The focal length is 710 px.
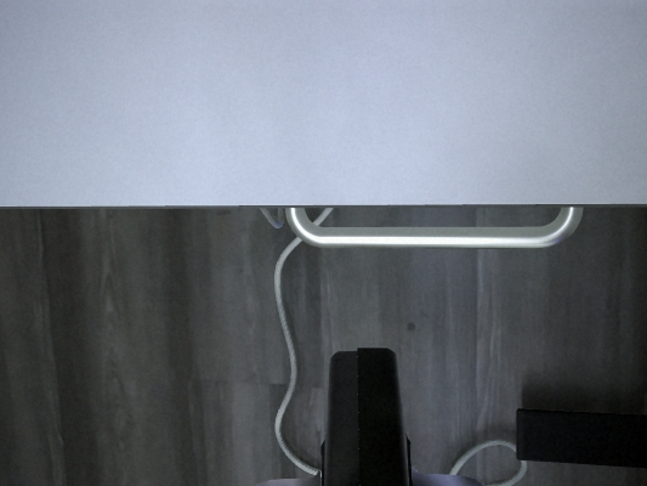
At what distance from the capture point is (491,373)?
101.9cm

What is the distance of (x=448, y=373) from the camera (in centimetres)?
103.5

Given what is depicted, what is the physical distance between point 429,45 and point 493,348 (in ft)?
3.07

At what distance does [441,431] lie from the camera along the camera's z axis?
1.05 metres

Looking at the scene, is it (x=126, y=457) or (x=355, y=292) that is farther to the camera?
(x=126, y=457)

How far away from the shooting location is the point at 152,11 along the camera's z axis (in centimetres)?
13.5

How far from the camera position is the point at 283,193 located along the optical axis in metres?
0.14

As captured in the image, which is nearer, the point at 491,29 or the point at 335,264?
the point at 491,29

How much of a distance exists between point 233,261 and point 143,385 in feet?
0.88

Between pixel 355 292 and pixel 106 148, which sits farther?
pixel 355 292

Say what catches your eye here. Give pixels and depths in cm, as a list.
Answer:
- white cable [291, 244]: 104.4 cm
- drawer [365, 235]: 26.3 cm

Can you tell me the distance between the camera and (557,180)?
122mm

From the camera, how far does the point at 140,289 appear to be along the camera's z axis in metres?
1.14

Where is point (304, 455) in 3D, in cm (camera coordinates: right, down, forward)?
(-3.0, 33.2, 111.7)

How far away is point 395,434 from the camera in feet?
0.33

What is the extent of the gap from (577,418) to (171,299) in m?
0.62

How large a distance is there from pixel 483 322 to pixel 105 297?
599mm

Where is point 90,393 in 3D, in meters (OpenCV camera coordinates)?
(-0.387, 0.249, 1.195)
